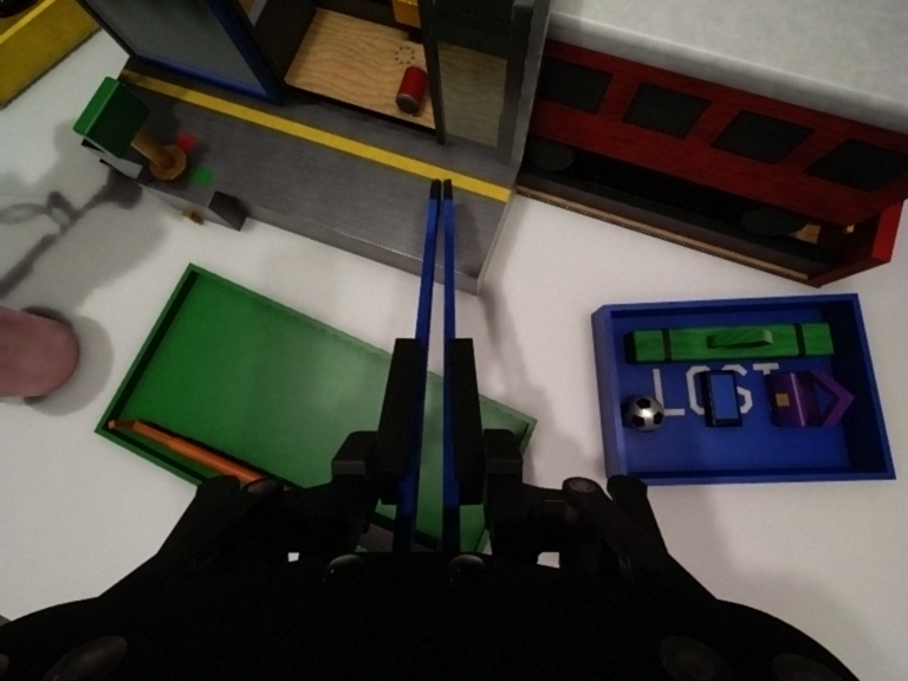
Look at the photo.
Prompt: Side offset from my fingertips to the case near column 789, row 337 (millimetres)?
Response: right by 202 mm

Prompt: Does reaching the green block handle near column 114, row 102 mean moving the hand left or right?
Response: left

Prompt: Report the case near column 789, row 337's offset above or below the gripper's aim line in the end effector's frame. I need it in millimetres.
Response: up by 13 mm

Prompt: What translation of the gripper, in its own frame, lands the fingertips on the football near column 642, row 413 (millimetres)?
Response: right by 114 mm; down by 28 mm; forward by 121 mm

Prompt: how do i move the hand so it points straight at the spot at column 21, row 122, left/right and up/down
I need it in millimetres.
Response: left by 331 mm; up by 167 mm

